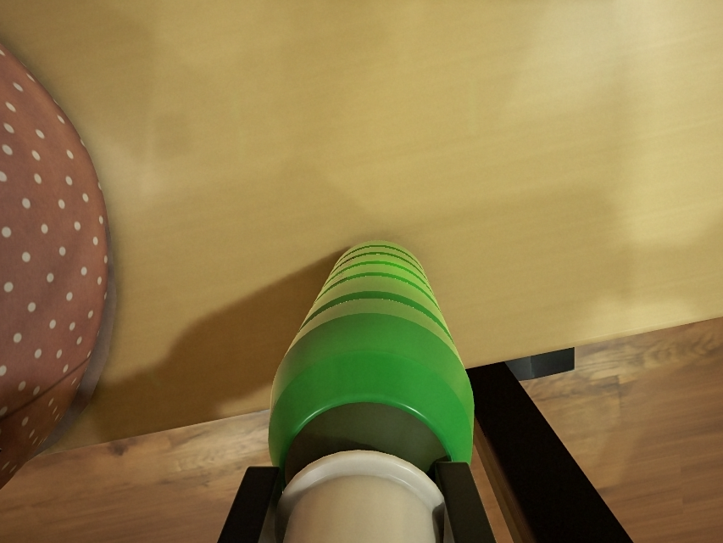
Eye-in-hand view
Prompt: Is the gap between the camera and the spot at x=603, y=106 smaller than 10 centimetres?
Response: Nope.

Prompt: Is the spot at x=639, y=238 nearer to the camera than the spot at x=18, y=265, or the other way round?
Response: The spot at x=18, y=265.

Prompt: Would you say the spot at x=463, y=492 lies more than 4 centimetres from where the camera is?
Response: Yep.

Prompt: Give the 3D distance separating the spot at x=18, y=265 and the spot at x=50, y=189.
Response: 4.5 centimetres.

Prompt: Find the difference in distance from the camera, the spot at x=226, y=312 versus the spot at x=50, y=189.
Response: 6.6 centimetres.

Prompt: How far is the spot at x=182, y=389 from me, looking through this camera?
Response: 30.4 centimetres.

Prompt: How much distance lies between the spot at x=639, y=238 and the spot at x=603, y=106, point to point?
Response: 9.0 centimetres.

